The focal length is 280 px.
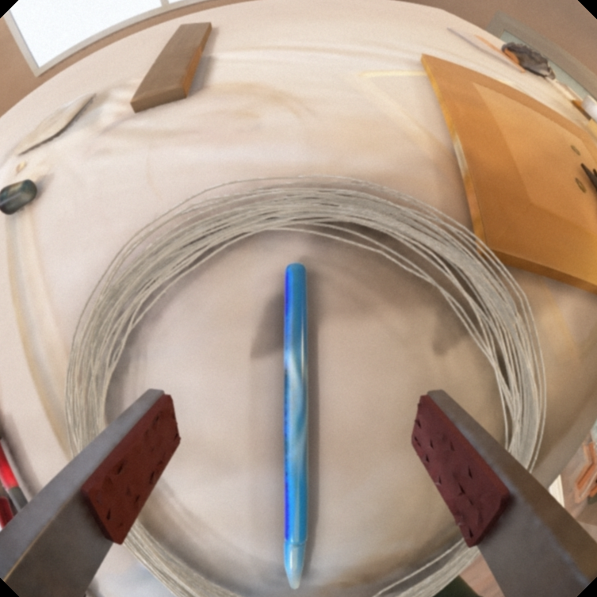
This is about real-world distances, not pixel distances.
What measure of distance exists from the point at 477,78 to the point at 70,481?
393 mm

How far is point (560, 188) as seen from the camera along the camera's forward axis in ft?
0.449

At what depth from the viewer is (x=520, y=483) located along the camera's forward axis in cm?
3.0

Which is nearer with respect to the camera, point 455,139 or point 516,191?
point 516,191

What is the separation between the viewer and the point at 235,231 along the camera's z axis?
11.3 cm

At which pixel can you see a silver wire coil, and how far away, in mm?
(472,267), 108 mm

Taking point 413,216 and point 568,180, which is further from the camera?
point 568,180

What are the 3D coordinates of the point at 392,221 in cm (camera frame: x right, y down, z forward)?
(4.1, -3.3, 11.5)

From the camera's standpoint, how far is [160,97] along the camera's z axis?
171 mm

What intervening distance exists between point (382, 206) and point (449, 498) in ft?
0.380

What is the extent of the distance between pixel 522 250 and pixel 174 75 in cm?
29.3

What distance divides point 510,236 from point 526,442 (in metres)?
0.103

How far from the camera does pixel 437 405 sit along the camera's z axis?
0.061 m

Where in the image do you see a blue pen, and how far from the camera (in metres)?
(296,298), 0.109 metres

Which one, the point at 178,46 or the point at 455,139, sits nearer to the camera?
the point at 455,139

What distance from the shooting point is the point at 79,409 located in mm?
81

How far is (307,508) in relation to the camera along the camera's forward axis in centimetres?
8.3

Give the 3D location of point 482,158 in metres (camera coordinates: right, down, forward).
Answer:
(0.119, -0.091, 0.140)

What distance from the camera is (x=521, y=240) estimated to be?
0.118 m

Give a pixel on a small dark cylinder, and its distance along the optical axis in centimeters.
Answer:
[8, 196], 12.7 centimeters
